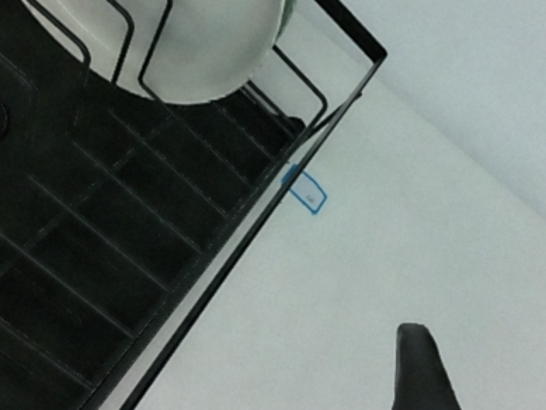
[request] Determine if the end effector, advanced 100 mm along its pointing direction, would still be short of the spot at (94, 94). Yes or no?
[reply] yes
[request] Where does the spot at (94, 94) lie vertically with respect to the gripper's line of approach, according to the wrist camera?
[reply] 43 mm up
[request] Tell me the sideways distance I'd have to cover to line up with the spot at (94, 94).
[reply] 178 mm to the left
